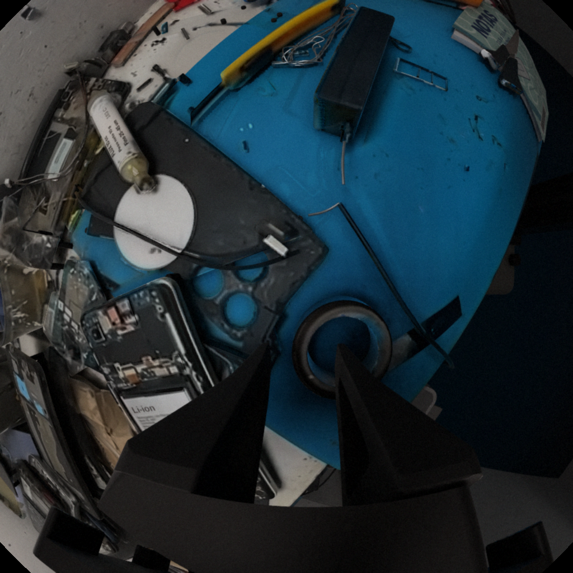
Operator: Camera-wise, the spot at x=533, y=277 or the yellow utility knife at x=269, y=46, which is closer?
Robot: The yellow utility knife at x=269, y=46
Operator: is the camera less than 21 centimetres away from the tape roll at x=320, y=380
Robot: Yep
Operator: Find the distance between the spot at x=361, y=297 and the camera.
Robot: 14 centimetres
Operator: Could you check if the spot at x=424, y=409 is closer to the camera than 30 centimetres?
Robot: Nope
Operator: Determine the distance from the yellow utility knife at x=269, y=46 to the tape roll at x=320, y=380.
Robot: 20 centimetres
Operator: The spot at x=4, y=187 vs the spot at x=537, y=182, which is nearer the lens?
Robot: The spot at x=4, y=187
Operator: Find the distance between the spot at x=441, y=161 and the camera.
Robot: 13 centimetres
